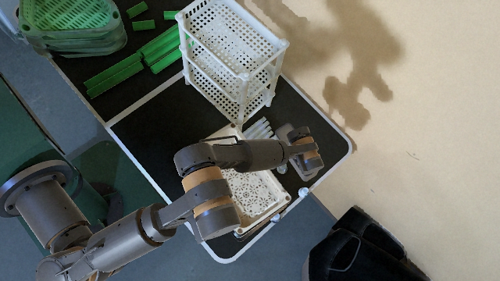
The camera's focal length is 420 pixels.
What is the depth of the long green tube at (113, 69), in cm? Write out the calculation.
Real span: about 20.5 cm
Edge pixels: (85, 86), (138, 56)
Span in pixels = sqrt((138 - 85)^2 + (86 - 56)^2) = 61 px
Depth = focal length * real span / span in pixels = 420 * 20.5 / 61 = 141.1 cm
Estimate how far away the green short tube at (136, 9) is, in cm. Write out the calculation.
Real span: about 8.1 cm
Edge pixels: (127, 15), (146, 4)
Span in pixels = sqrt((146 - 127)^2 + (15 - 4)^2) = 22 px
Depth = focal length * real span / span in pixels = 420 * 8.1 / 22 = 154.6 cm
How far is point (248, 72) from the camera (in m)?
1.07
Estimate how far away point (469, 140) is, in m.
1.01
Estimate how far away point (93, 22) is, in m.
1.39
